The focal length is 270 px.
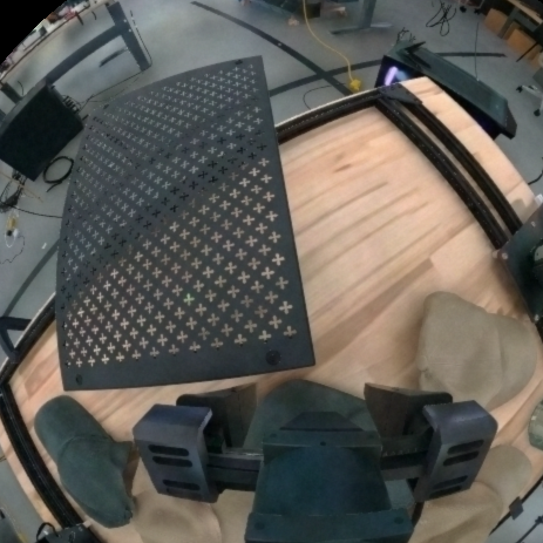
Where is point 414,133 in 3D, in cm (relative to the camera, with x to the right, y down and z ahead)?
(20.6, -21.9, 33.0)

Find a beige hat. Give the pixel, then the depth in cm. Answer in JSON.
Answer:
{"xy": [447, 353], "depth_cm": 21.8}

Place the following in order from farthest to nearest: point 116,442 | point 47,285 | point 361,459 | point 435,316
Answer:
point 47,285, point 116,442, point 435,316, point 361,459

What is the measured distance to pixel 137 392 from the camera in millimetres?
296

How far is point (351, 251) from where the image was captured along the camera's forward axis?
0.312 m

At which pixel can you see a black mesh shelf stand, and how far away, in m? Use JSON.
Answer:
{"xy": [209, 365], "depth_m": 0.163}

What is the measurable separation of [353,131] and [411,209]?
0.489 feet

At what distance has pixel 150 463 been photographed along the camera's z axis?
0.097m

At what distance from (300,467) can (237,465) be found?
45mm

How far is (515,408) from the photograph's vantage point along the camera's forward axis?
0.233 meters

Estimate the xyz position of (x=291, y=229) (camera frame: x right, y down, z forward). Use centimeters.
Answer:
(1.3, -2.9, 18.0)

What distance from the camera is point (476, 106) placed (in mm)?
674

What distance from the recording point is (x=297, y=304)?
0.167 m

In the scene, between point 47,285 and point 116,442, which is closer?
point 116,442

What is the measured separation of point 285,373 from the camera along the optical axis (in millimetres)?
286

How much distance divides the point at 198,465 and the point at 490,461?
1.282 feet

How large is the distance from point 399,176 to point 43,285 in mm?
1931

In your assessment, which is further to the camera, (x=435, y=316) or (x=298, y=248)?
(x=298, y=248)

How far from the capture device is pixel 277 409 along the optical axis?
0.810 ft
